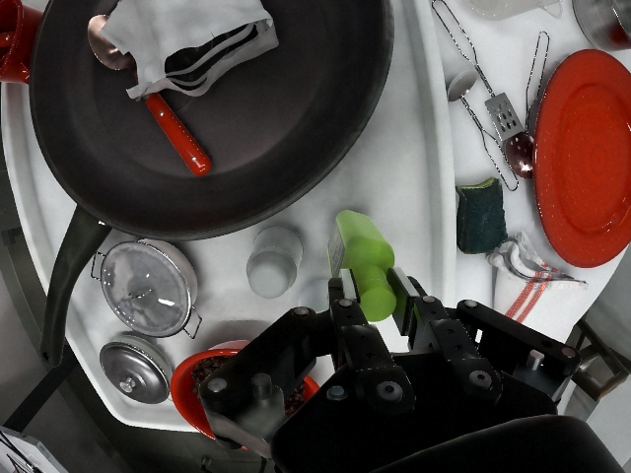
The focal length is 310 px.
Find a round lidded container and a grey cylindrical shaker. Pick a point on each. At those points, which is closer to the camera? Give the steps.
Round lidded container: at (141, 300), depth ≈ 25.4 cm
Grey cylindrical shaker: at (272, 266), depth ≈ 20.9 cm
Compare the depths: 20.9 < 25.4
Closer to the camera: grey cylindrical shaker
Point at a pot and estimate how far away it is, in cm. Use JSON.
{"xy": [182, 264], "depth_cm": 26.5}
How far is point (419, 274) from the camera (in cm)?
28.9
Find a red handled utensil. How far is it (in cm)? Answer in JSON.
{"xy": [175, 125], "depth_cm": 22.9}
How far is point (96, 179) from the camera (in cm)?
22.7
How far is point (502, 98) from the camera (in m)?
0.236
